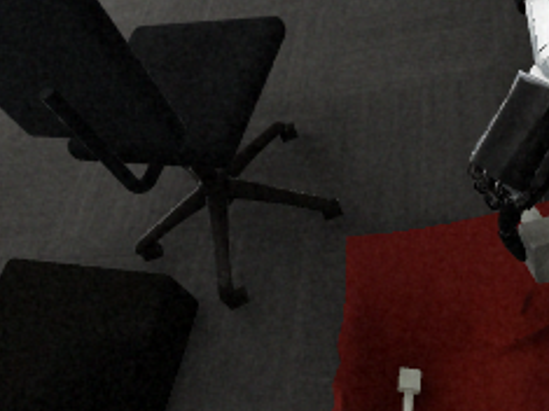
estimated depth of the spot at pixel <318, 381> - 135 centimeters
camera distance difference the black case at <10, 393> vs the white block-headed rod at <547, 239> - 95 centimeters
straight-line distance the black case at <10, 393> to the white block-headed rod at <547, 239> - 140 centimeters
greater camera distance (the spot at pixel <178, 349>, the spot at pixel <370, 381>) - the spot at pixel <178, 349>
farther object (the spot at pixel <363, 330> | the spot at pixel <47, 337>) - the spot at pixel <47, 337>
the spot at pixel <47, 337> ↔ the spot at pixel <363, 330> distance - 86 centimeters
